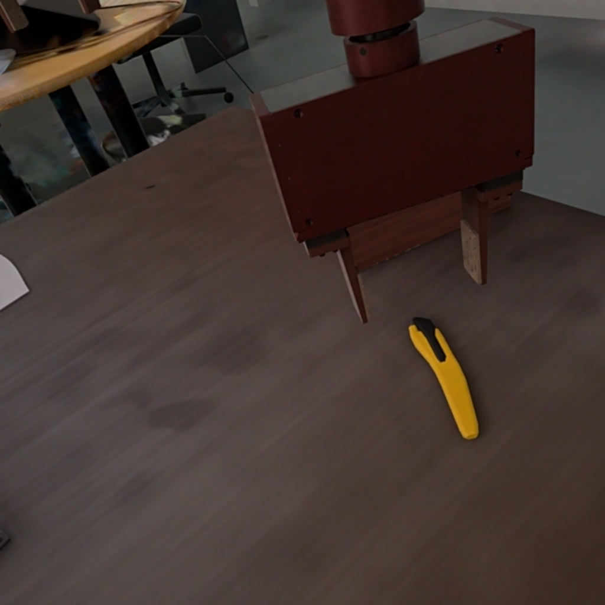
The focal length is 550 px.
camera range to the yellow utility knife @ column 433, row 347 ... 14.6 in
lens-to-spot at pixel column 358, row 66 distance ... 10.8 in
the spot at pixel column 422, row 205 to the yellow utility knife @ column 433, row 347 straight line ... 5.2 in
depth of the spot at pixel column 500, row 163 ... 12.1 in
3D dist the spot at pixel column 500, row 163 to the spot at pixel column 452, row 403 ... 5.6 in
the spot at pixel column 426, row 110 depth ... 11.1 in
